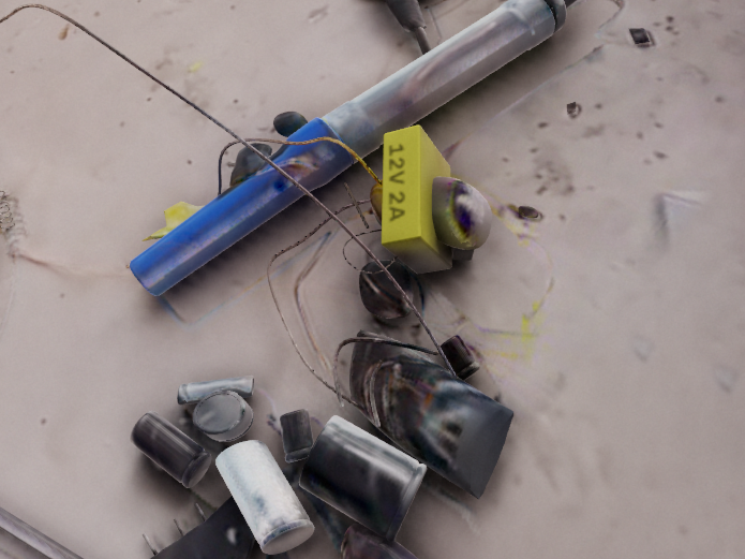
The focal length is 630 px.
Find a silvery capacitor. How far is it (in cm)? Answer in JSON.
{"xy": [264, 498], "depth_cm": 15.5}
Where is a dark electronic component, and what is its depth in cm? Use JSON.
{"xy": [413, 412], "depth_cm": 16.2}
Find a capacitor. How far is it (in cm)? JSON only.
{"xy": [368, 488], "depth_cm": 15.0}
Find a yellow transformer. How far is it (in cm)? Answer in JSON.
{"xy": [443, 212], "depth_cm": 17.4}
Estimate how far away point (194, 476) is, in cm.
16.7
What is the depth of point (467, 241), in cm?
17.4
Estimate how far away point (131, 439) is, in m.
0.171
